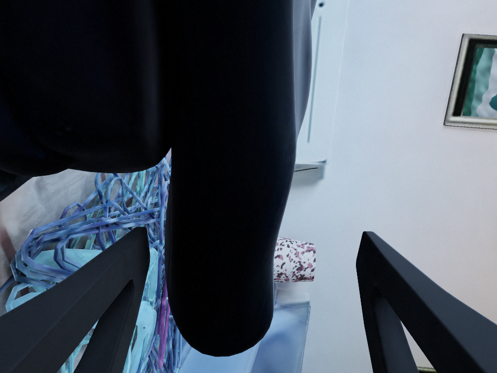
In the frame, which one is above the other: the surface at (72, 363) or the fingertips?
the fingertips

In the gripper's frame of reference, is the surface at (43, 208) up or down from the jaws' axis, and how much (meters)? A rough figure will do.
down: 0.15

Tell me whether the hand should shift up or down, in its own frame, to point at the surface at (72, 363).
down

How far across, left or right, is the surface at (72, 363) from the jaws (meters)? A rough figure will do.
left: 0.20

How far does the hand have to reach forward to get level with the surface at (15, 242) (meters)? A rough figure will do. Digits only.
0.15

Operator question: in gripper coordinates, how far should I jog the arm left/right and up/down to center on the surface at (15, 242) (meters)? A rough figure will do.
left: 0.21 / down: 0.15

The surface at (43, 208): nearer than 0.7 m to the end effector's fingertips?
yes

